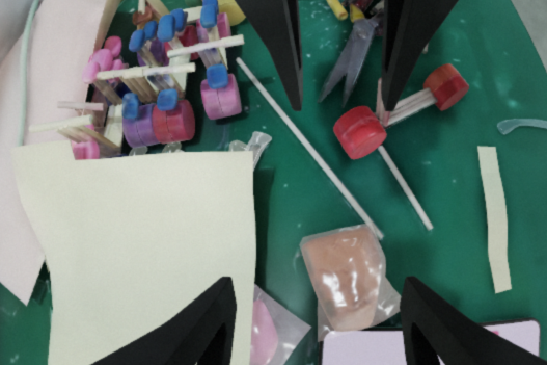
The left/right displacement of the pale yellow strip relative to the tool tip is 0.138 m right.
Given the pink clay @ (270, 330) and the toy scooter @ (164, 120), the closer one to the gripper is the pink clay.
The orange clay @ (342, 287) appears at a camera distance of 0.201 m.
To bring the tool in line with the orange clay @ (342, 287), nudge it right.
The gap between the jaw tips and the scissors is about 0.243 m.
Measured along the approach axis, the fingertips are short of the pale yellow strip by 0.126 m.
